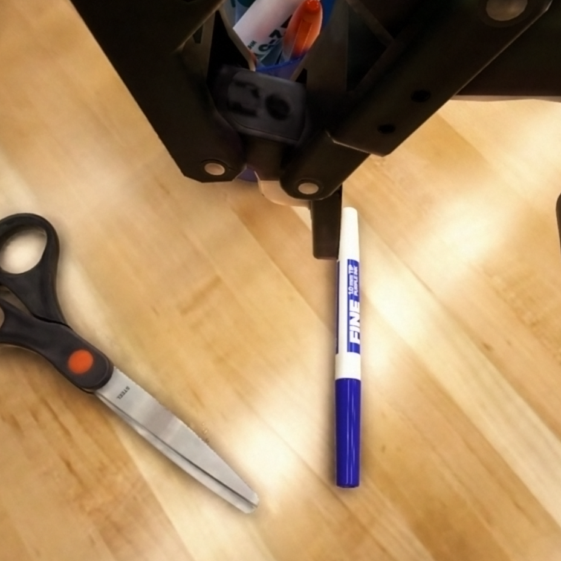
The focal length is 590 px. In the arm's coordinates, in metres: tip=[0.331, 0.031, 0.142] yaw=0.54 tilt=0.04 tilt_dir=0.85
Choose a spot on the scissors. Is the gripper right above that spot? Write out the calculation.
Scissors: at (49, 327)
Spot straight below the gripper: (386, 355)
Offset right in the picture ≈ -0.155 m
Offset up in the picture ≈ 0.003 m
Picture right, in the arm's axes = (cos(yaw), sin(yaw)) = (cos(0.54), sin(0.54)) = (0.858, 0.514)
Picture up, in the arm's axes = (-sin(yaw), cos(yaw)) = (-0.514, 0.858)
Move = offset right × picture right + offset up × picture up = -0.155 × (0.858, 0.514) + 0.003 × (-0.514, 0.858) = (-0.135, -0.077) m
Target = tip + move = (0.331, 0.031) + (-0.135, -0.077) = (0.196, -0.046) m
Length of the move = √((-0.135)² + (-0.077)²) = 0.155 m
Lined up (within 0.02 m)? 0.155 ≥ 0.02, so no
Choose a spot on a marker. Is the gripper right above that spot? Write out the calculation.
Marker: at (351, 357)
Spot straight below the gripper: (386, 355)
Offset right in the picture ≈ -0.018 m
Offset up in the picture ≈ -0.004 m
Picture right, in the arm's axes = (cos(yaw), sin(yaw)) = (cos(0.54), sin(0.54)) = (0.858, 0.514)
Picture up, in the arm's axes = (-sin(yaw), cos(yaw)) = (-0.514, 0.858)
Move = offset right × picture right + offset up × picture up = -0.018 × (0.858, 0.514) + (-0.004) × (-0.514, 0.858) = (-0.013, -0.013) m
Target = tip + move = (0.331, 0.031) + (-0.013, -0.013) = (0.318, 0.018) m
Length of the move = √((-0.013)² + (-0.013)²) = 0.018 m
Lined up (within 0.02 m)? 0.018 < 0.02, so yes
